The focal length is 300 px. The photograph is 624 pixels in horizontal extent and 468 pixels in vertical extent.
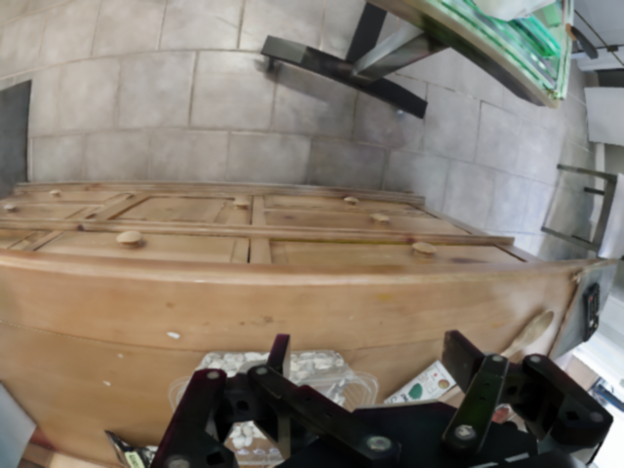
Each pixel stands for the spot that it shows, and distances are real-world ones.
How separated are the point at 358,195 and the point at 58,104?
1.301 metres

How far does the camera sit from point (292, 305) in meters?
0.275

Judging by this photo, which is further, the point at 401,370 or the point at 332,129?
the point at 332,129

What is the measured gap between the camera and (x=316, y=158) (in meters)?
1.102

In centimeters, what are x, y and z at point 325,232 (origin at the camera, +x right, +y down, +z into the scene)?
(2.5, -0.3, 55.8)

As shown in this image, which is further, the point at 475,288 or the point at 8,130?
the point at 8,130

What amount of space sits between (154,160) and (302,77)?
25.09 inches

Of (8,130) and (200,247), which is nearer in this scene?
(200,247)

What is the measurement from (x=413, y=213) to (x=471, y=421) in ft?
2.862

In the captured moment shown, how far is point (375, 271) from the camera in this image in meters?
0.301

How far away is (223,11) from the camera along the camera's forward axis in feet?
2.849

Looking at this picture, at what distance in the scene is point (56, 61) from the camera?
76.2 cm

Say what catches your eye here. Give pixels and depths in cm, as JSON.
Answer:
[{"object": "wooden furniture", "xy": [390, 210], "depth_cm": 88.6}, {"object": "chair", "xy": [608, 217], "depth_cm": 98.3}]

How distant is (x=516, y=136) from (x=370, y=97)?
85.5cm

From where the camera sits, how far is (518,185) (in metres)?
1.319

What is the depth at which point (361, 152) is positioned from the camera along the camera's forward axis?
44.31 inches

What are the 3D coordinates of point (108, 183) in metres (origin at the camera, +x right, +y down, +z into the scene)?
(-0.740, -0.183, 0.895)

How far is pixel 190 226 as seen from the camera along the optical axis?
0.511m
